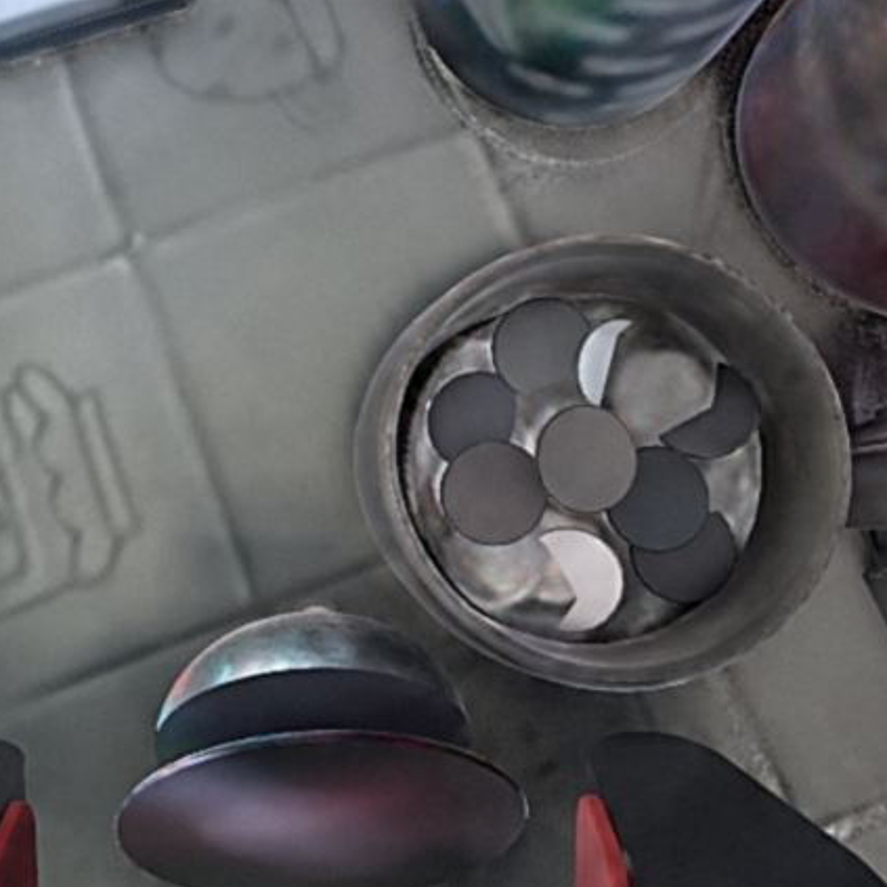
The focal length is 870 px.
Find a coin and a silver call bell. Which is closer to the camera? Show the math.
Coin: at (493, 477), depth ≈ 19.7 cm
Silver call bell: at (336, 734), depth ≈ 14.7 cm
Compare the depths: 14.7 < 19.7
Answer: silver call bell
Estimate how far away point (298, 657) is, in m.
0.161
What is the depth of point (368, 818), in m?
0.169
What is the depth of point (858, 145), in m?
0.181
